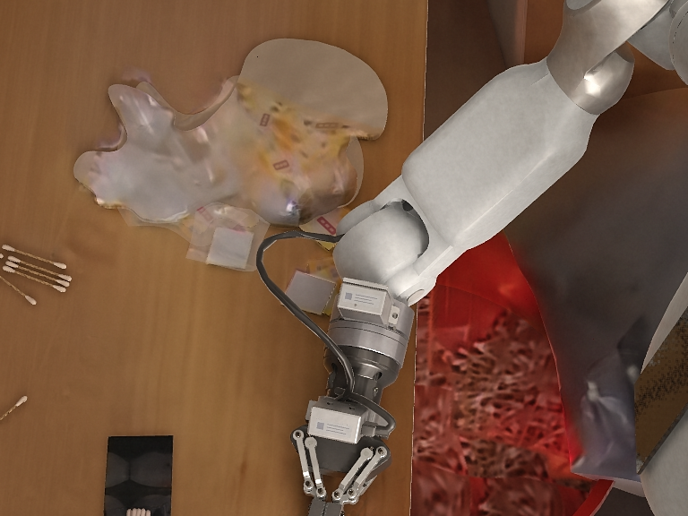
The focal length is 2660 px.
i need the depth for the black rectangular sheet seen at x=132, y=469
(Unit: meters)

2.45 m

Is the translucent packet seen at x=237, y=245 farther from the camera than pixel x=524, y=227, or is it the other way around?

Pixel x=524, y=227

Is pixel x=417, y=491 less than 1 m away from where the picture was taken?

No

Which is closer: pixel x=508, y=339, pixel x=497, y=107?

Pixel x=497, y=107

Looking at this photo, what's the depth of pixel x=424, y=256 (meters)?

2.43 m

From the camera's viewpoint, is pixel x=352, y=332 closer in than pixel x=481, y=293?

Yes

